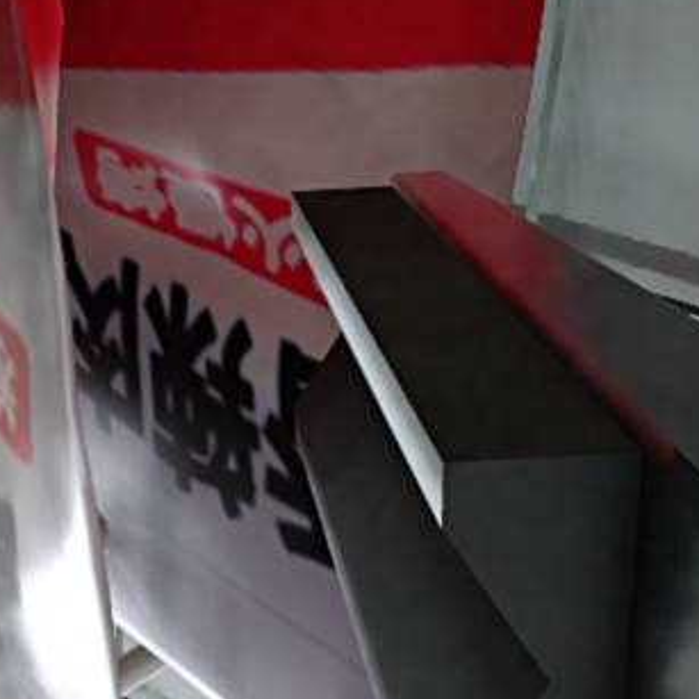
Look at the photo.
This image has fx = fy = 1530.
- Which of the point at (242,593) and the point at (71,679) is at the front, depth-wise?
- The point at (71,679)
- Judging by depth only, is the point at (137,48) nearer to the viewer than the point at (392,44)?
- No
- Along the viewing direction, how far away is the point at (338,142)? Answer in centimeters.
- ~14.6 centimetres
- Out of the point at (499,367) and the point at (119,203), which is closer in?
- The point at (499,367)
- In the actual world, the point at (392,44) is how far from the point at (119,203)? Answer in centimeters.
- ~4.9 centimetres
